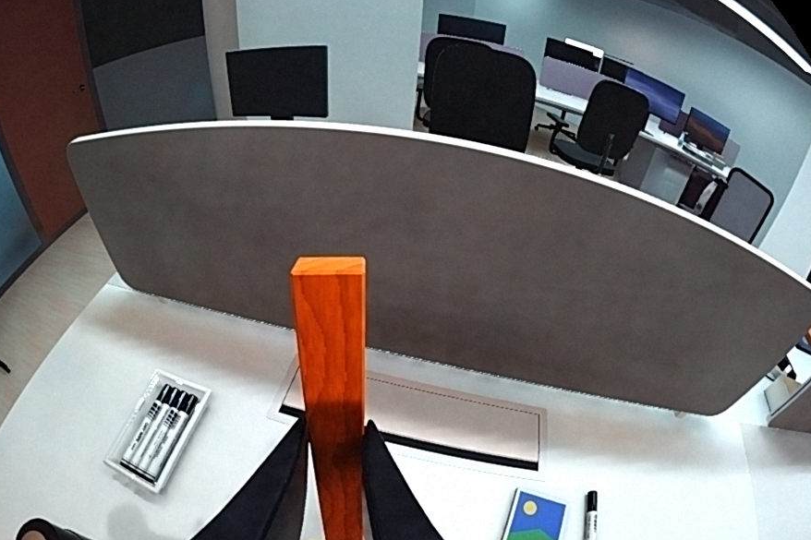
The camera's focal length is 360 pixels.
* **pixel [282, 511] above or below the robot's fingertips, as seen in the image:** below
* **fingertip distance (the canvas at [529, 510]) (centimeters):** 40.2
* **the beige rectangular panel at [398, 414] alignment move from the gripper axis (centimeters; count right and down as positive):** (5.6, 25.9)
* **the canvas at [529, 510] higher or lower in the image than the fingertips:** lower
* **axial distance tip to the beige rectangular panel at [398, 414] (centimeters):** 28.6
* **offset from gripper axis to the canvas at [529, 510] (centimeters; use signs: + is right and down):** (21.9, 30.6)
